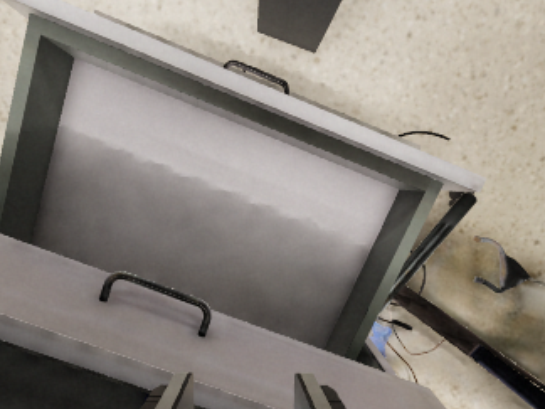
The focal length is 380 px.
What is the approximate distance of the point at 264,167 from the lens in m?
0.593

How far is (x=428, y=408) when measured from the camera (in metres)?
0.347

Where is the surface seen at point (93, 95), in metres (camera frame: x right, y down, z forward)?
(-0.259, -0.148, 0.574)

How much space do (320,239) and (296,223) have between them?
4.6 centimetres

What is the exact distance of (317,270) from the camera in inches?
23.89

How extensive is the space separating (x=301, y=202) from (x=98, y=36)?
1.095 ft

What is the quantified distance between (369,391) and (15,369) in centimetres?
35.0

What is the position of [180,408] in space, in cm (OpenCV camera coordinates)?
(-3.0, 6.7, 11.2)

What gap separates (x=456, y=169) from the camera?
493 mm

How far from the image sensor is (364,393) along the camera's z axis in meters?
0.325

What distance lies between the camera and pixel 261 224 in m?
0.598

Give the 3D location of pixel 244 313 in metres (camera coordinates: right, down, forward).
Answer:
(-0.047, 0.184, 0.604)

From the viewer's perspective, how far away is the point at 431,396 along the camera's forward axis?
38.0 centimetres

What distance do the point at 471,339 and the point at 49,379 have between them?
95.4 cm

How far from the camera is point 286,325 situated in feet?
1.998

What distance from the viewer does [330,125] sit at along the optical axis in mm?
482
